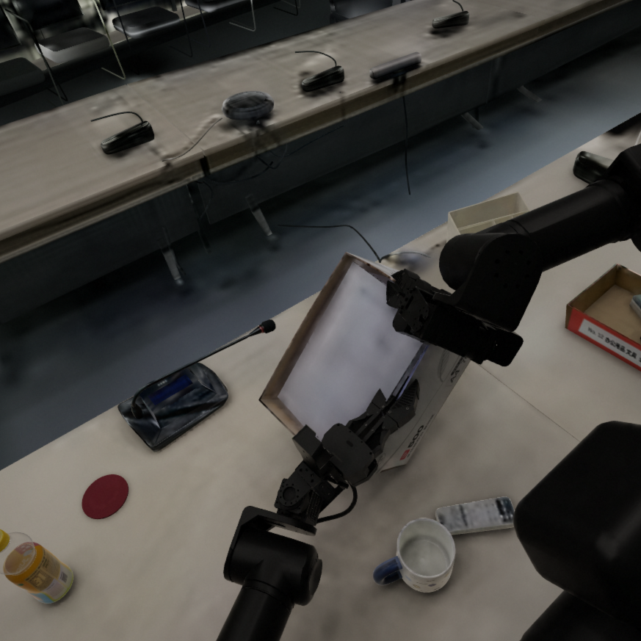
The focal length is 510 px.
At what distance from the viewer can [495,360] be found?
69.7 cm

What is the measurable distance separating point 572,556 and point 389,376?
1.542ft

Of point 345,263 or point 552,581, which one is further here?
point 345,263

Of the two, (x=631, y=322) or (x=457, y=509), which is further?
(x=631, y=322)

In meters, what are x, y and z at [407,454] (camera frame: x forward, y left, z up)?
(1.004, -0.169, -0.258)

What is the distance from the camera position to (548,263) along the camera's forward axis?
1.959 feet

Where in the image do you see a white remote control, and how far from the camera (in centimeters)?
(492, 512), 93.6 centimeters

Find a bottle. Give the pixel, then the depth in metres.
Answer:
[20, 562], 0.817 metres

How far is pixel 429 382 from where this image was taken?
878mm

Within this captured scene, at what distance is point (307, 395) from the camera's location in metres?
0.944

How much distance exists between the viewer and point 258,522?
813 millimetres

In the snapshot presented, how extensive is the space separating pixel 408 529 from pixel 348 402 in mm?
246

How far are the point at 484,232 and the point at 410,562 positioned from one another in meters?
0.613

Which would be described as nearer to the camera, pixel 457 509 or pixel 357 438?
pixel 357 438

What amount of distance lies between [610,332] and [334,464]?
754mm

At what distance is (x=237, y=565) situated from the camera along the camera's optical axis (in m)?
0.738

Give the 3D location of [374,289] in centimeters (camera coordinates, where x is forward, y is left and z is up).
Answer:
(88.2, -9.4, 5.3)

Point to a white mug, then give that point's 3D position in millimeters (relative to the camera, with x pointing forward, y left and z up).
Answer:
(426, 568), at (902, -183, -428)

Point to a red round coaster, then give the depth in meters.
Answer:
(105, 501), 1.047 meters

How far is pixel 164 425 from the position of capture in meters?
1.131

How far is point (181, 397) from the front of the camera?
1.146m
